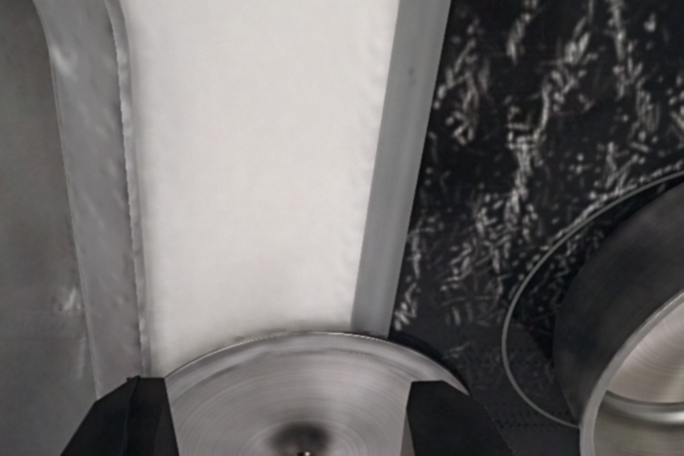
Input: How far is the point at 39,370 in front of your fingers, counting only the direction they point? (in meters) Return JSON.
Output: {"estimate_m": 0.079}
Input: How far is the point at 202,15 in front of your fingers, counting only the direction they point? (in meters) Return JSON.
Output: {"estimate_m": 0.043}
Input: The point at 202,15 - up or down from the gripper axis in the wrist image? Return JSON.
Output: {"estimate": "up"}
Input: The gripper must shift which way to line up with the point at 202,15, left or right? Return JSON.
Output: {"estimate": "left"}
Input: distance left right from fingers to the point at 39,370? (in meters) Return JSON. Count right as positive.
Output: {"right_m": -0.087}
